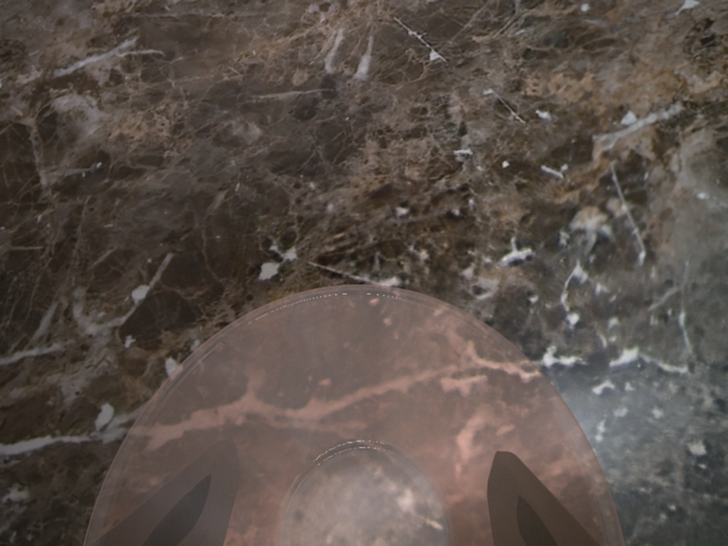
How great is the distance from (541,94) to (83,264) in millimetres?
234

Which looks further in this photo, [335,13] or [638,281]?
[335,13]

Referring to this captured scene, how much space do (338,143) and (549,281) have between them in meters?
0.116

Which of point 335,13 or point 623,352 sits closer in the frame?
point 623,352

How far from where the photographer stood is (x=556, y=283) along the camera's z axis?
154mm

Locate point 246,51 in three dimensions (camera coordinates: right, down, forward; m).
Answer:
(-0.060, -0.112, 0.178)

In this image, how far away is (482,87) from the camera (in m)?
0.166

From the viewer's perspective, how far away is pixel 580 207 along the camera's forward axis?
15.7cm

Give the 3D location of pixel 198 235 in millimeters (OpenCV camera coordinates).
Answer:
(-80, -18, 170)

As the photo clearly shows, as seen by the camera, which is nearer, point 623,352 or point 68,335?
point 623,352

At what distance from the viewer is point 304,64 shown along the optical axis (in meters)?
0.175

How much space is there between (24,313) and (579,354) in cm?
26.0

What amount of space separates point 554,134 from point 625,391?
0.116 m

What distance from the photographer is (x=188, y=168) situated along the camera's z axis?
0.174 metres

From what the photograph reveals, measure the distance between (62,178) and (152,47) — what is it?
0.081 meters

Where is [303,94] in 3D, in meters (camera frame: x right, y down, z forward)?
(-0.030, -0.088, 0.173)

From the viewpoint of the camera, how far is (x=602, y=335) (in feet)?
0.492

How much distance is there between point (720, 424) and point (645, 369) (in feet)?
0.112

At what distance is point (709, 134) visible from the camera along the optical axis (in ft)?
0.511

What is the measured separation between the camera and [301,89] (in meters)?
0.174

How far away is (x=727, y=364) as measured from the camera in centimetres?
14.5
